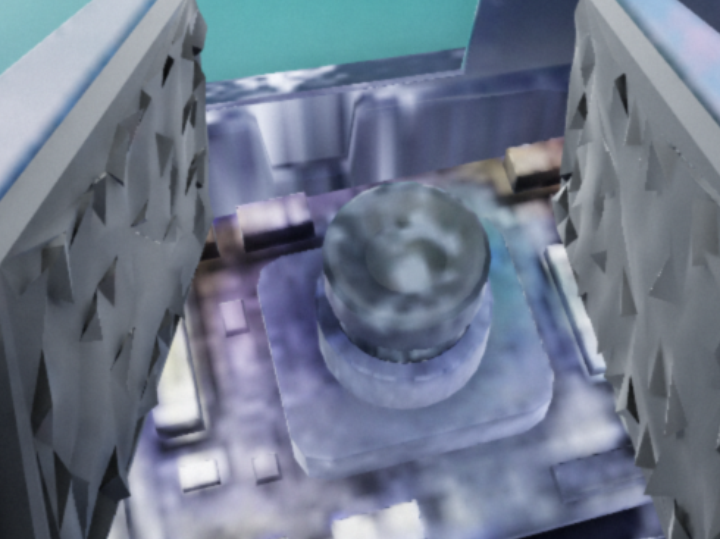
Find the distance between point (667,5) and the camera. Give it in mm.
Along the camera's viewing axis, point (667,5) is 79 millimetres out.

Find the distance between point (203,257) and the camera. Give it in mm.
Along the camera's viewing axis, point (203,257) is 110 millimetres out.

Find the distance between point (479,24) and the camera. Give it in mm.
Along the camera's viewing axis, point (479,24) is 114 millimetres out.

